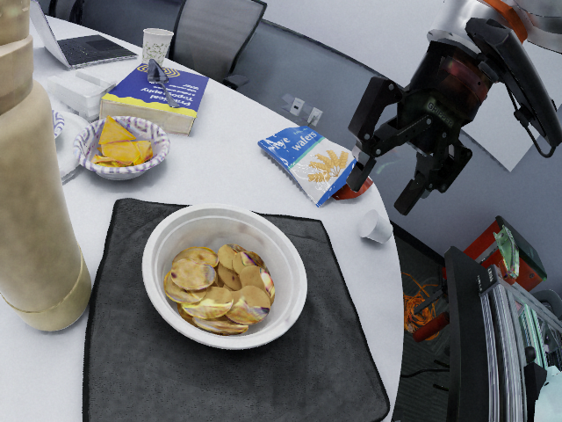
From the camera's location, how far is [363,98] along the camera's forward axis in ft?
0.718

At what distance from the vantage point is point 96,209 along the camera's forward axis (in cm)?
28.9

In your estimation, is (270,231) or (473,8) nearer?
(473,8)

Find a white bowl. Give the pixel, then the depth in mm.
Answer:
[197, 229], 280 mm

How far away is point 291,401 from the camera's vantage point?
220 mm

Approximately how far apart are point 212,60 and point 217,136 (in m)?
1.172

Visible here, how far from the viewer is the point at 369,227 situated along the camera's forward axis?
430 mm

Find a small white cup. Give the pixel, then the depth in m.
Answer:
(369, 226), 0.431 m

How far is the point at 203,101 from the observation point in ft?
1.957

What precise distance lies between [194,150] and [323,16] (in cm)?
142.8

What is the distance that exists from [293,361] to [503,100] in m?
1.734

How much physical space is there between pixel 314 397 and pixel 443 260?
200.2cm

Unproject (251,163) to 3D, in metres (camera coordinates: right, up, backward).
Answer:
(-0.053, 0.086, -0.483)

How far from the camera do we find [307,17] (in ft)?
4.442

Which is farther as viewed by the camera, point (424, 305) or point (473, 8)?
point (424, 305)

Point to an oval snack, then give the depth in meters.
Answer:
(187, 277), 0.241 meters

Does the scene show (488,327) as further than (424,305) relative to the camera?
No

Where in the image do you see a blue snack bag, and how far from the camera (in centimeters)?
[296, 154], 50.0 centimeters

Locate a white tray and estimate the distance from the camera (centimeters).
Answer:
(88,88), 42.6 centimeters

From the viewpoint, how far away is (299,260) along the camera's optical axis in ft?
0.893

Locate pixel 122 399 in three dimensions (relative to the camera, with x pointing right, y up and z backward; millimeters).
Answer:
(-134, -159, -162)

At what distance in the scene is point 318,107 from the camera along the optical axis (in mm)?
1673
